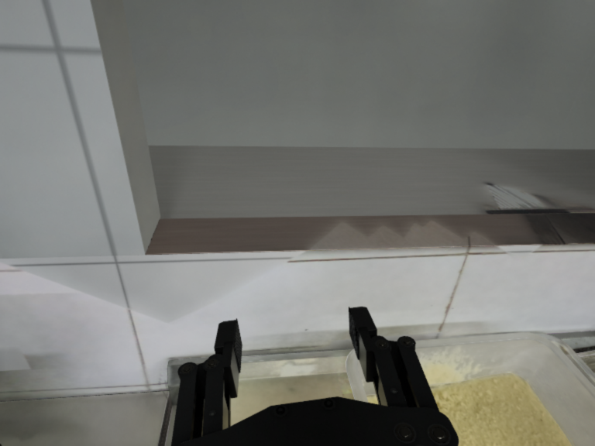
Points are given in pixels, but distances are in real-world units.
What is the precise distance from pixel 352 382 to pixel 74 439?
1.735 feet

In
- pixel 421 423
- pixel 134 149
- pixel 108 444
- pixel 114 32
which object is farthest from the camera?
pixel 108 444

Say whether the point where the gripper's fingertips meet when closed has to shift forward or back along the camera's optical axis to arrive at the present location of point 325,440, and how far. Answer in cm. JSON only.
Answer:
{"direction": "back", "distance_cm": 6.7}

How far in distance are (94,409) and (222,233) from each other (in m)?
0.436

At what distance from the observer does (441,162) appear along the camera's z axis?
1128 millimetres

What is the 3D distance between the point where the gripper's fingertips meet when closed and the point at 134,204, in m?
0.430

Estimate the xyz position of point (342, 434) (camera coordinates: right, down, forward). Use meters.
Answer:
(0.014, 0.066, 0.113)

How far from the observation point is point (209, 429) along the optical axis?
0.121 metres

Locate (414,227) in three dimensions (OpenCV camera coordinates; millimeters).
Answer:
(222, 8, 687)

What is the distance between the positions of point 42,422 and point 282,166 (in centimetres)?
78.0

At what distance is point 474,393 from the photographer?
0.597m

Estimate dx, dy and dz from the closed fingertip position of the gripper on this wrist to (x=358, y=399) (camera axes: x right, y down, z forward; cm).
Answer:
(8.3, 18.7, 30.6)

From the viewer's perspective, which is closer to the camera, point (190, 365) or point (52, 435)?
point (190, 365)

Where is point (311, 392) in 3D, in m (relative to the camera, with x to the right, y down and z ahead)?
(0.026, 0.313, 0.668)

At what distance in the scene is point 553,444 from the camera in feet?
1.746

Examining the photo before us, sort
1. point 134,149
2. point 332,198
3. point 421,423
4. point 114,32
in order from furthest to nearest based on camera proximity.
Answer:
point 332,198, point 134,149, point 114,32, point 421,423

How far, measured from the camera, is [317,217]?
69.9cm

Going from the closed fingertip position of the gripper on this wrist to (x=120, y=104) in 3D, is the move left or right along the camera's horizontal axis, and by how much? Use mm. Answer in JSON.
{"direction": "left", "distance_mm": 233}

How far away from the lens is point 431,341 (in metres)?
0.575

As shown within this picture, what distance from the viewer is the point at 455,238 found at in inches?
26.03

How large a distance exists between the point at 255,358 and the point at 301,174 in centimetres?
51.2

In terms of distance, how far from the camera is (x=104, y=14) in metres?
0.433

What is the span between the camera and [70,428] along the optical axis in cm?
66.8

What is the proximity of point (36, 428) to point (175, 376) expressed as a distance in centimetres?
26.7

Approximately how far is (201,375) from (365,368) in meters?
0.068

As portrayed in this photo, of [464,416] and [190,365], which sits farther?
[464,416]
